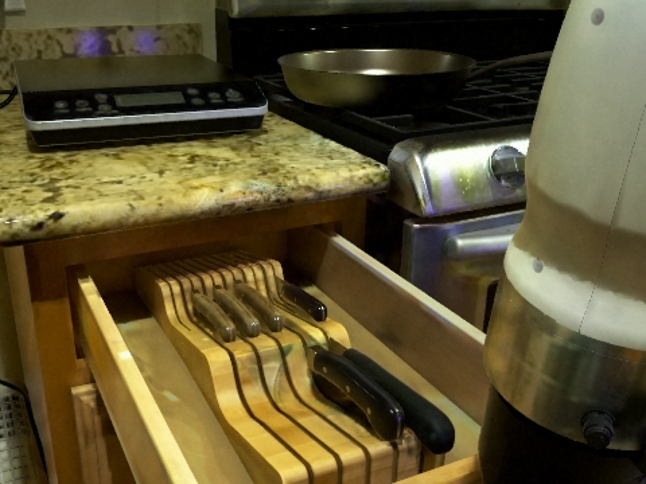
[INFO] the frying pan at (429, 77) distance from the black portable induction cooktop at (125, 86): 376 mm
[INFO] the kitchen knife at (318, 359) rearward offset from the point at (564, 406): 325 mm
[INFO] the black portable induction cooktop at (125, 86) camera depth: 865 mm
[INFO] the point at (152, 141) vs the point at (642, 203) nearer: The point at (642, 203)
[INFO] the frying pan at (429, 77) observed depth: 886 mm
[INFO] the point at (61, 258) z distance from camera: 679 mm
